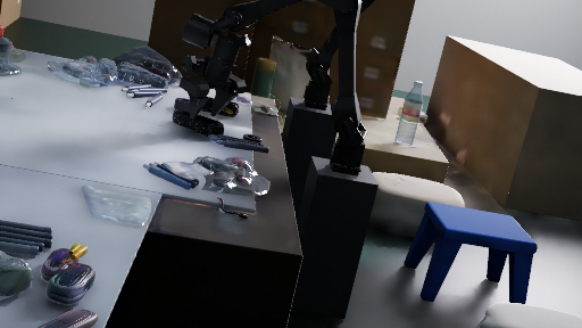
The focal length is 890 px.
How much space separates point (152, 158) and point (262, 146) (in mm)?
315

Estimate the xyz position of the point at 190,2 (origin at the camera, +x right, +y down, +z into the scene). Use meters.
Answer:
(-0.345, -0.551, 3.042)

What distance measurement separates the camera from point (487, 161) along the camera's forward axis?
137.91 inches

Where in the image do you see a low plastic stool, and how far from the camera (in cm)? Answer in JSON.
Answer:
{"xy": [504, 240], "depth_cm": 228.7}

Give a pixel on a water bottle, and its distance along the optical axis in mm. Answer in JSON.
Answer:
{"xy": [415, 108], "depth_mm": 3044}

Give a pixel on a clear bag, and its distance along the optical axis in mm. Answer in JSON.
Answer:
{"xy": [139, 208], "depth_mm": 1519}

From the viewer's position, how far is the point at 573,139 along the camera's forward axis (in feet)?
10.602

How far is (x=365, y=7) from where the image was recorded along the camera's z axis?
2.541 metres

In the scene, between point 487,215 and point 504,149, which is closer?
point 487,215

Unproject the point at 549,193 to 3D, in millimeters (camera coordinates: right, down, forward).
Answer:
(958, 107, 3287)

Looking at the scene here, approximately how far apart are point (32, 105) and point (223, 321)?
785mm

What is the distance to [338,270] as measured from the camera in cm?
205.4

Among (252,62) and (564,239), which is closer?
(564,239)

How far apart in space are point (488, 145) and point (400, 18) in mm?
627

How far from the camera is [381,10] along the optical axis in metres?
3.311

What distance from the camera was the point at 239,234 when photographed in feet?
5.078

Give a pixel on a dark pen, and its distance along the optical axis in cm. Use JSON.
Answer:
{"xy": [28, 243], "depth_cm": 128.4}

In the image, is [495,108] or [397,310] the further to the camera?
[495,108]

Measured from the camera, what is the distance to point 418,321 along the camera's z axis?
217.3 cm

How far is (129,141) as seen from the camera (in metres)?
1.906

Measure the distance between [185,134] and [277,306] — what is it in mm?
641
